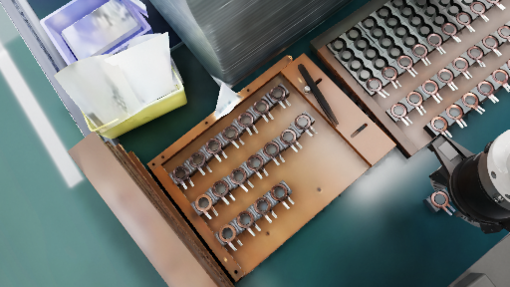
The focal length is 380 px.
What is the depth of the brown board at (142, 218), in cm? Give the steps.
Physical size ≈ 4.7 cm
Edge pixels: (127, 231), (156, 208)
Apparent size = √((156 − 127)² + (231 − 208)²) = 37 px
Distance from the camera = focal length × physical size ÷ apparent size = 380 × 4.7 ÷ 37 = 48.3 cm
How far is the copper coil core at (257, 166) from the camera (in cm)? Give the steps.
Physical size ≈ 3.3 cm
Edge pixels: (250, 173), (266, 159)
Apparent size = √((266 − 250)² + (173 − 159)²) = 21 px
Distance from the camera = focal length × physical size ÷ apparent size = 380 × 3.3 ÷ 21 = 59.7 cm
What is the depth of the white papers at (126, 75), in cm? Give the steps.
Physical size ≈ 16.1 cm
Edge pixels: (76, 103), (170, 52)
Apparent size = √((170 − 76)² + (103 − 52)²) = 107 px
Distance from the camera = focal length × physical size ÷ apparent size = 380 × 16.1 ÷ 107 = 57.2 cm
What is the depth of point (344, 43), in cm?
63.5
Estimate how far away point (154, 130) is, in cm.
62.8
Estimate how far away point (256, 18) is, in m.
0.52
